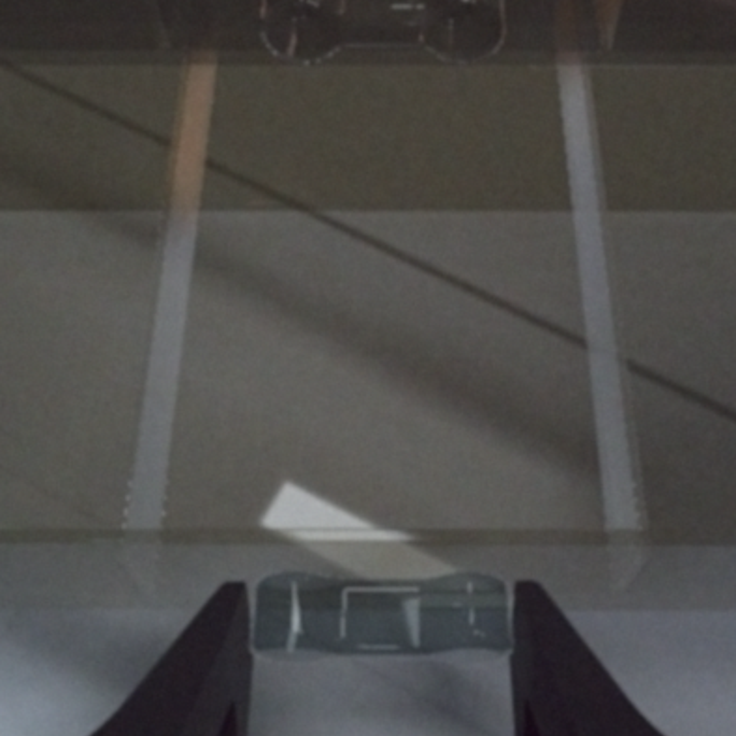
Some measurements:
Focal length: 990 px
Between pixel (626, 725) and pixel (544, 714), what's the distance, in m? About 0.014 metres.
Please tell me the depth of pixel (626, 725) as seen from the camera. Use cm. About 9.2 centimetres.
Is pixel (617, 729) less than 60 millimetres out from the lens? No.
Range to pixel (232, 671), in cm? About 11.6 centimetres.
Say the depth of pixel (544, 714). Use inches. About 4.1 inches.
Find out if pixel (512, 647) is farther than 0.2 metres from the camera No.
